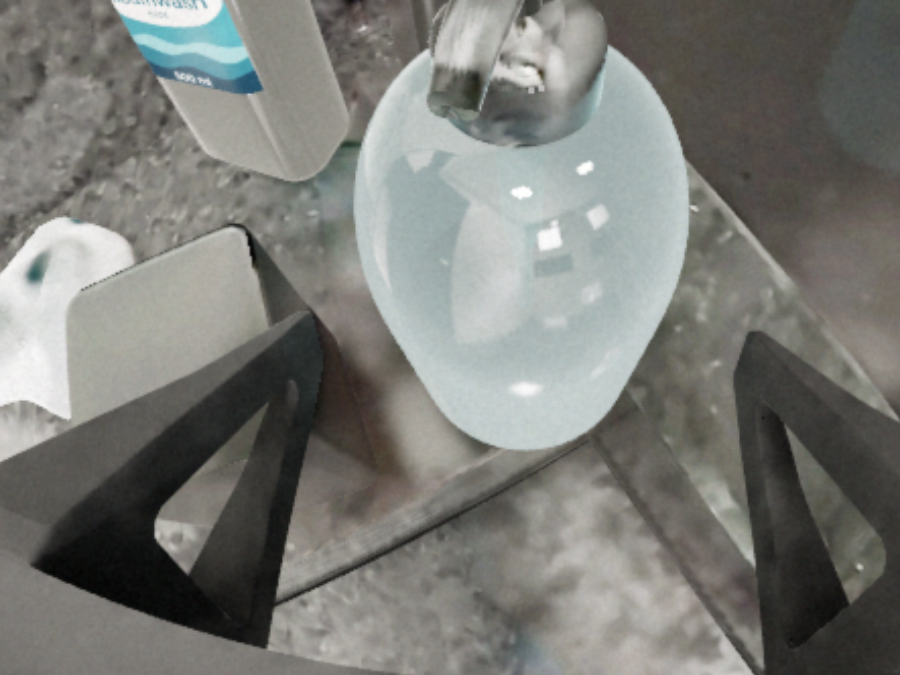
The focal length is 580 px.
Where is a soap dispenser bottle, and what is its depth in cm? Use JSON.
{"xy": [470, 295], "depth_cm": 9.7}
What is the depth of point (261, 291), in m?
0.138
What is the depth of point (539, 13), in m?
0.079
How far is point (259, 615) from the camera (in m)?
0.083
